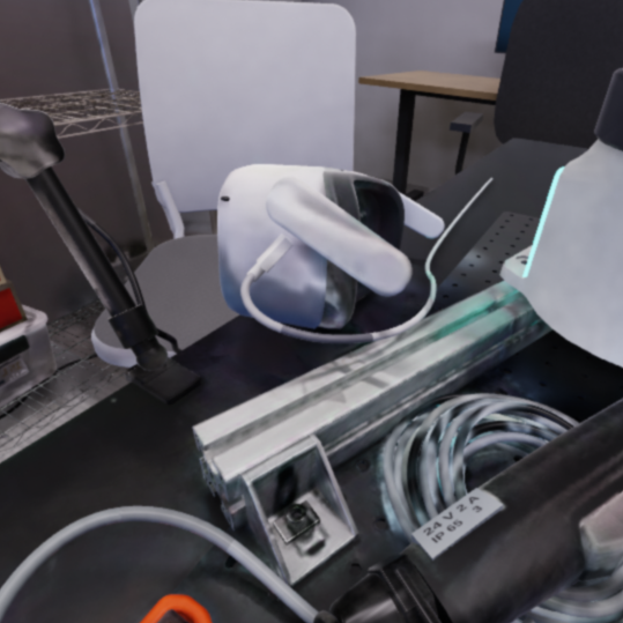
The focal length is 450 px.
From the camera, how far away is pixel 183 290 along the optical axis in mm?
874

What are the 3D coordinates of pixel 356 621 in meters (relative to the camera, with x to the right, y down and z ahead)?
(0.015, 0.100, 0.147)

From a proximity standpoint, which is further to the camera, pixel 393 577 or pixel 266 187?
pixel 266 187

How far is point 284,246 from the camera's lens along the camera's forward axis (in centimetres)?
23.6

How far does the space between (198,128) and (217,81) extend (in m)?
0.11

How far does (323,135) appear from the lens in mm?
994

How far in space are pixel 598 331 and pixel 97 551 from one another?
27.8cm

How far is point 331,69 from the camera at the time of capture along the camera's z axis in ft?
3.09

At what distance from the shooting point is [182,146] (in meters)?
1.02

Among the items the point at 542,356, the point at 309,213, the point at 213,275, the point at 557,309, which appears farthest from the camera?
the point at 213,275

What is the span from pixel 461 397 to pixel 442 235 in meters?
0.31

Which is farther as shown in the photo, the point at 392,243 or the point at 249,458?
the point at 392,243

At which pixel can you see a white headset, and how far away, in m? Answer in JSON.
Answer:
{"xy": [294, 247], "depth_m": 0.265}

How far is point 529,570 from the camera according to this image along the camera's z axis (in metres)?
0.15

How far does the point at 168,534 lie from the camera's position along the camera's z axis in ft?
0.77

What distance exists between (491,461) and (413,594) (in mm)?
120

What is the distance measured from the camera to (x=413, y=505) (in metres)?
0.22

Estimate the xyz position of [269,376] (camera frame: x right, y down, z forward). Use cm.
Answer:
(-2.8, 4.6, 32.8)
